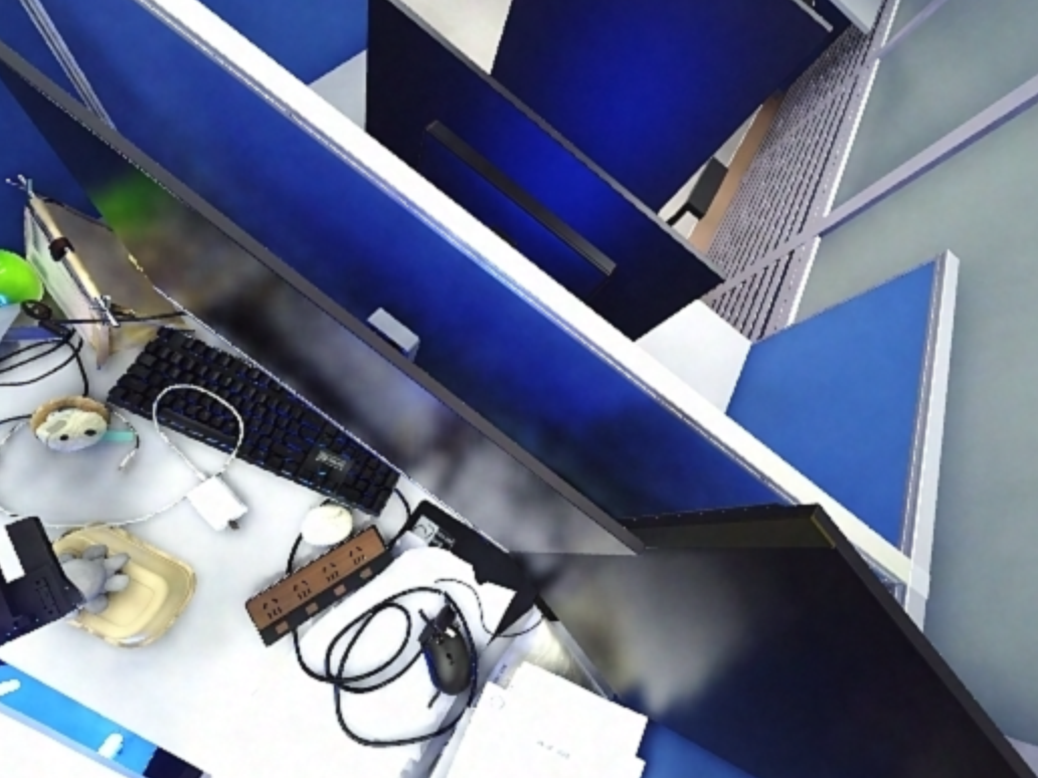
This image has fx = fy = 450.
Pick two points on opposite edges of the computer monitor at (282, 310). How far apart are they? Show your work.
Actual span ≈ 61.8 cm
Edges: (24, 112), (600, 554)
Span in the image = √((600 - 24)² + (554 - 112)²) = 726 px
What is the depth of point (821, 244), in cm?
134.4
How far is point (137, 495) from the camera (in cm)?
64.7
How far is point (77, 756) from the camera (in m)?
0.552
